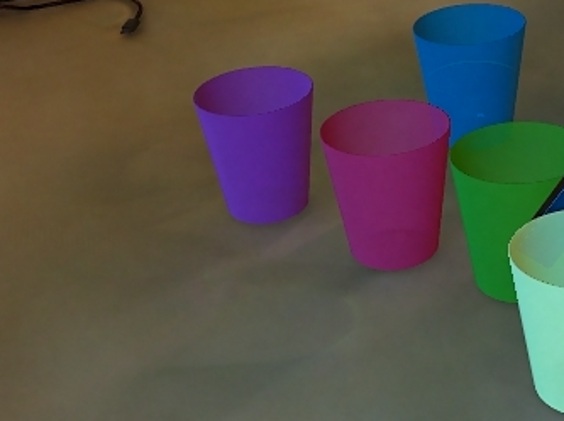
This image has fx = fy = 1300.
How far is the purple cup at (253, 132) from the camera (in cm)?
87.2
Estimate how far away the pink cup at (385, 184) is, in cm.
79.5
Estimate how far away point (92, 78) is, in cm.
108.5
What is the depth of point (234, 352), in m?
0.721
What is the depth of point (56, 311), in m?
0.777
